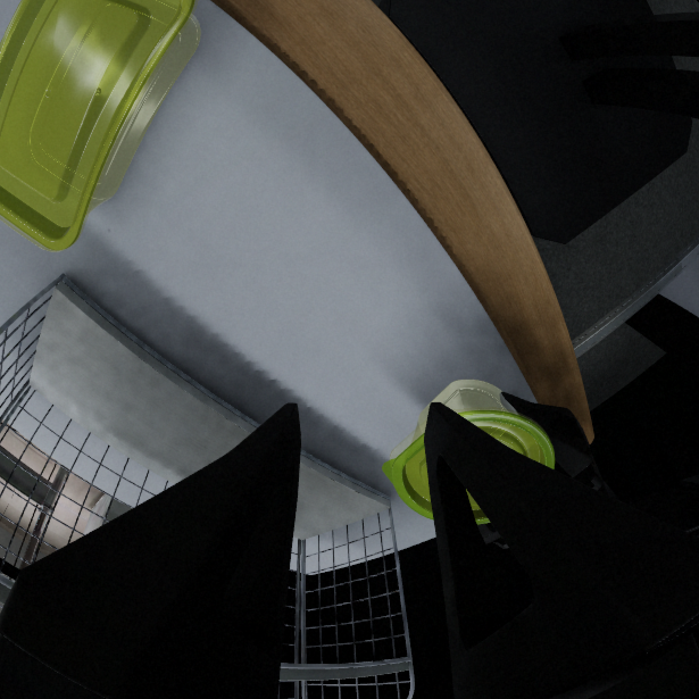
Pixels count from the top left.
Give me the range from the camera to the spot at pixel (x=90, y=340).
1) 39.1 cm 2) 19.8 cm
2

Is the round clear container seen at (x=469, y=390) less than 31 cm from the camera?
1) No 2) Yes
2

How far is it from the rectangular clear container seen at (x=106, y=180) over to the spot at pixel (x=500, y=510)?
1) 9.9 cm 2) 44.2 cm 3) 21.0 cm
3

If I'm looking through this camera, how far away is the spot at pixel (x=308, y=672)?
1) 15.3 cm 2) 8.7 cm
1

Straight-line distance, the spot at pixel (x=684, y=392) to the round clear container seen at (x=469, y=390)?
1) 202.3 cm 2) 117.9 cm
2

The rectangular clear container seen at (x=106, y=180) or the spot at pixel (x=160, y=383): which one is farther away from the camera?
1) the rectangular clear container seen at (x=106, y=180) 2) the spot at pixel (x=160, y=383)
2

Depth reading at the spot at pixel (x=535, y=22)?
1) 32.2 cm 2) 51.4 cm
1

